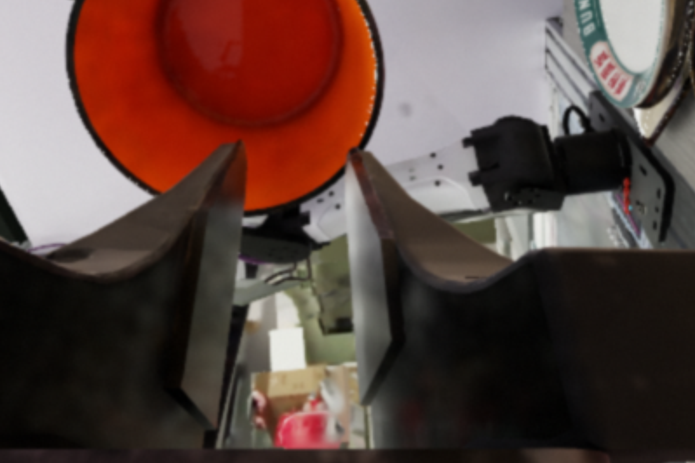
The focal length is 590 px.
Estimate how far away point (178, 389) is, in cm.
8.5
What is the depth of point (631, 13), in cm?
46.8
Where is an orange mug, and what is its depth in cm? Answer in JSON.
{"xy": [246, 25], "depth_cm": 23.9}
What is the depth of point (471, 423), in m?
0.053
